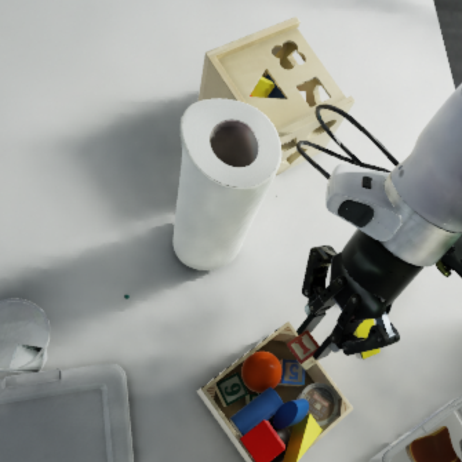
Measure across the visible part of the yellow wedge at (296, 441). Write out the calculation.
Real size ~ 5.5 cm
Edge pixels: (284, 458), (314, 420)
Size in the image = sqrt((314 - 284)**2 + (458 - 420)**2) = 48 px
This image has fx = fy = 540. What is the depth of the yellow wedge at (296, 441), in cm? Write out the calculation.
Depth = focal length * real size / size in the image = 540 * 5.5 / 48 = 61.9 cm
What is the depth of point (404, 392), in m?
0.743
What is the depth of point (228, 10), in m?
0.859
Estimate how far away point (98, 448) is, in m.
0.616
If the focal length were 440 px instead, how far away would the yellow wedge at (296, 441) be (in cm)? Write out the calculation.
Depth = focal length * real size / size in the image = 440 * 5.5 / 48 = 50.4 cm
